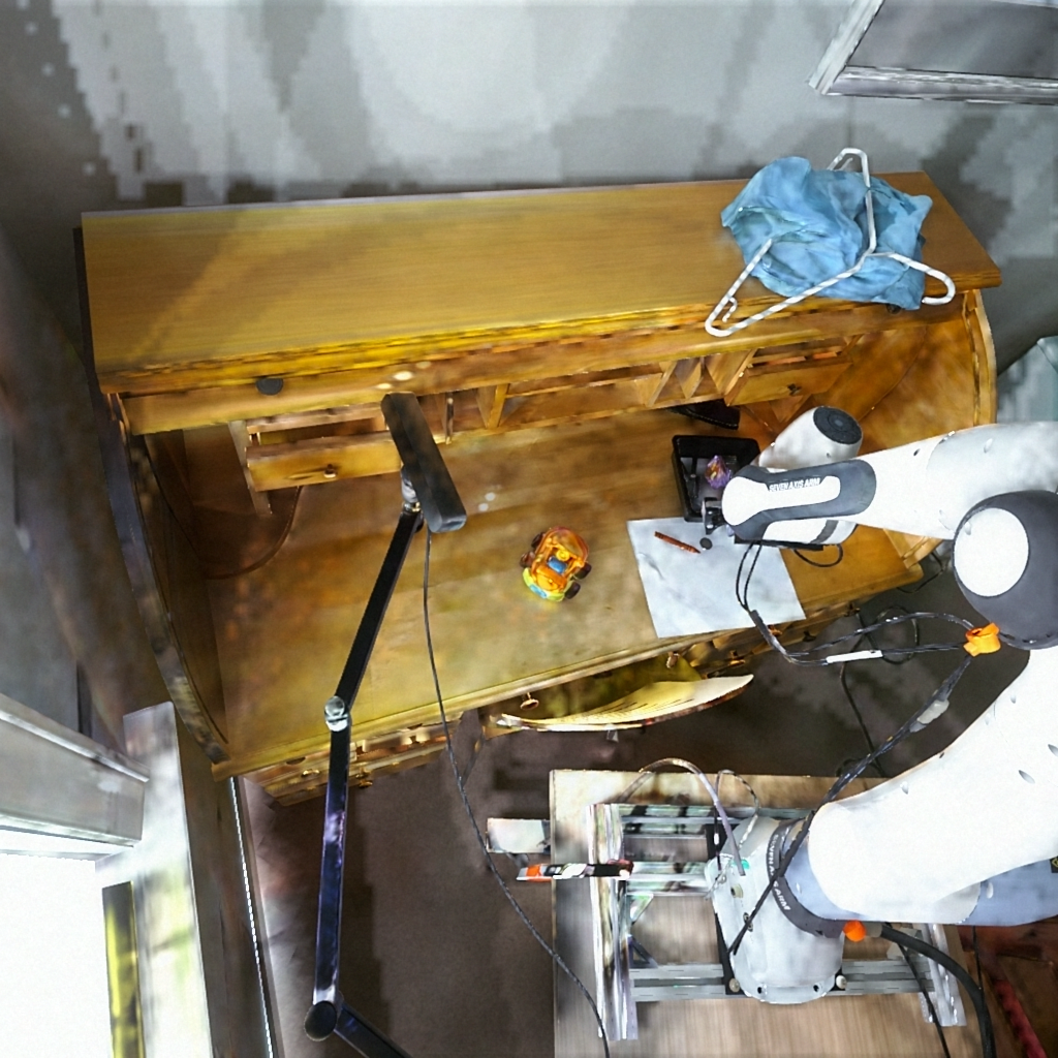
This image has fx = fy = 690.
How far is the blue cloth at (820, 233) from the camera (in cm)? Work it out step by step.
True size ≈ 29.7 cm
Endpoints: (723, 209), (922, 258)
Apparent size = √((922 - 723)² + (258 - 209)²) = 205 px
Depth = focal length · true size / apparent size = 690 · 29.7 / 205 = 100.0 cm
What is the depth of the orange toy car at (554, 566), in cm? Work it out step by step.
True size ≈ 11.9 cm
Endpoints: (537, 594), (576, 534)
Apparent size = √((576 - 537)² + (594 - 534)²) = 72 px
Depth = focal length · true size / apparent size = 690 · 11.9 / 72 = 114.0 cm
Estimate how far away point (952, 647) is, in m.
0.570
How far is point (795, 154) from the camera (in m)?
1.085
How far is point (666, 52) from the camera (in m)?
0.865
